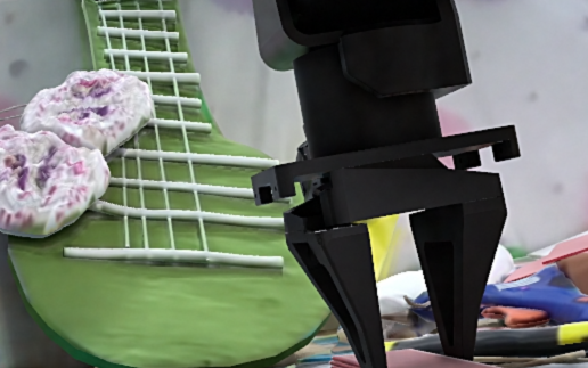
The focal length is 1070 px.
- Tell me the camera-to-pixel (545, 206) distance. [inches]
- 38.8 inches.
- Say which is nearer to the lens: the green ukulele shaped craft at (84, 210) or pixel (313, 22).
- Pixel (313, 22).
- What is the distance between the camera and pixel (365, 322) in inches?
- 17.3 inches.
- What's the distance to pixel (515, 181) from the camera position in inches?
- 38.6 inches.
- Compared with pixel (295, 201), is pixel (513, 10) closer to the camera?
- No.
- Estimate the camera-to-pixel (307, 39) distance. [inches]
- 17.1 inches.
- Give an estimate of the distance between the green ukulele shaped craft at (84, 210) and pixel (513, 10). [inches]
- 19.7 inches.
